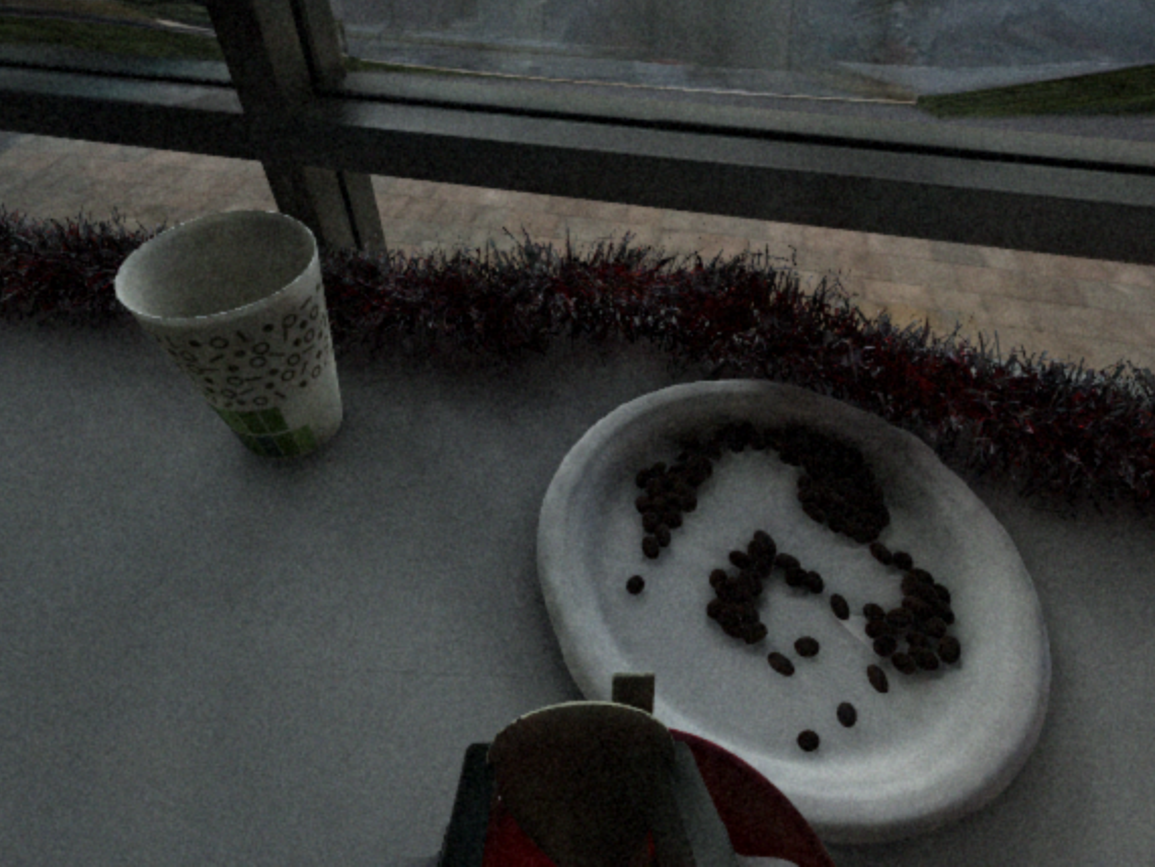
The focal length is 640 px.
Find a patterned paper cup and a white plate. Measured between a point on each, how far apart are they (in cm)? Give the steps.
Patterned paper cup: at (258, 373), depth: about 30.3 cm
White plate: at (789, 464), depth: about 35.2 cm
Gap across the image: about 27.6 cm
Depth gap = 35.2 - 30.3 = 4.9 cm
Total distance = sqrt(gap across the image^2 + depth gap^2) = sqrt(27.6^2 + 4.9^2) = 28.0 cm
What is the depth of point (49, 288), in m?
0.438
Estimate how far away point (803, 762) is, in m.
0.247
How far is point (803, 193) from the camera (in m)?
0.482
